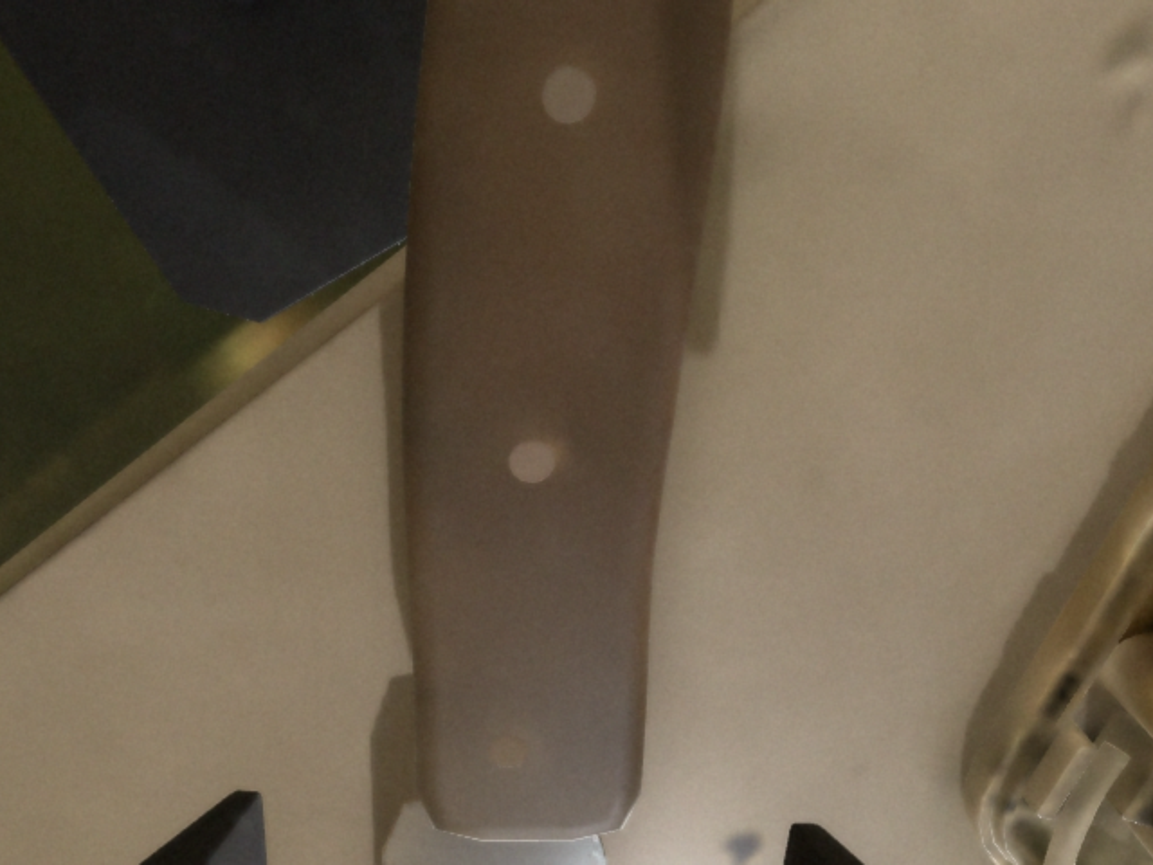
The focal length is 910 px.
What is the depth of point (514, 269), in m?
0.094
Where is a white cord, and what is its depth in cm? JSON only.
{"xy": [1108, 768], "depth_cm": 12.2}
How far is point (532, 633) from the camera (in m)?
0.111
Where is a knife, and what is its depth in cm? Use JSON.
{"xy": [582, 143], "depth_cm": 8.9}
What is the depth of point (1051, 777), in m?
0.124
